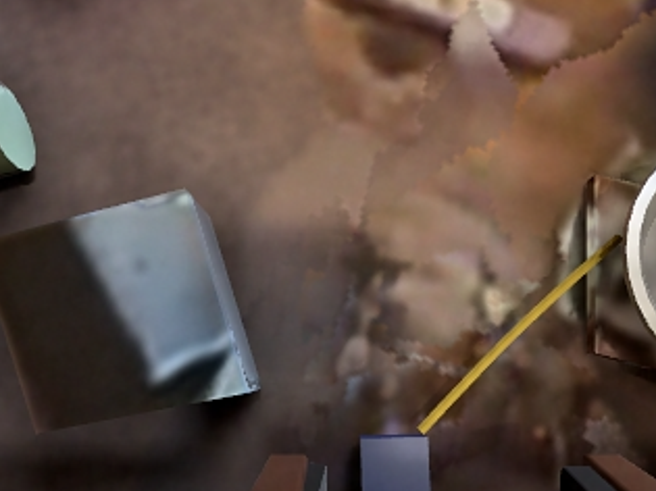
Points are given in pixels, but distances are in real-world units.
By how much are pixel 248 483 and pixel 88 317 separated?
0.116ft

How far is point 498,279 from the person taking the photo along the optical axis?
9.5cm

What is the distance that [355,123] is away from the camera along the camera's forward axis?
3.97 inches

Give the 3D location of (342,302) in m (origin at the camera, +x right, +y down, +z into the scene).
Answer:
(0.002, 0.009, 0.095)

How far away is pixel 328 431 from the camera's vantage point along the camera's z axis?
3.57 inches

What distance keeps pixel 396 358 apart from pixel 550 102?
52 millimetres

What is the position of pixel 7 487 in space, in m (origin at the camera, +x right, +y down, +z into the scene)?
(-0.049, 0.037, 0.090)

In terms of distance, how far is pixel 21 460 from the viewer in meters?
0.091

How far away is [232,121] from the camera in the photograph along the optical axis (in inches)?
3.99

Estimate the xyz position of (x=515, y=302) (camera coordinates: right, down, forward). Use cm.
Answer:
(3.1, 0.9, 9.4)

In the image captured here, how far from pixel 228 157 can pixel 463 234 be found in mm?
42

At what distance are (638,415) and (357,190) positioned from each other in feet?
0.189

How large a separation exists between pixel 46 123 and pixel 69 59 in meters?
0.012

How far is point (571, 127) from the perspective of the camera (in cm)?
10.0

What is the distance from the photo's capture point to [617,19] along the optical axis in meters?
0.104

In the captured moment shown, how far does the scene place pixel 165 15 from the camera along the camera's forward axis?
10.5cm

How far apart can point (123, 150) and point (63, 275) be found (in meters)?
0.029

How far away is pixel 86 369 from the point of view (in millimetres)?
77
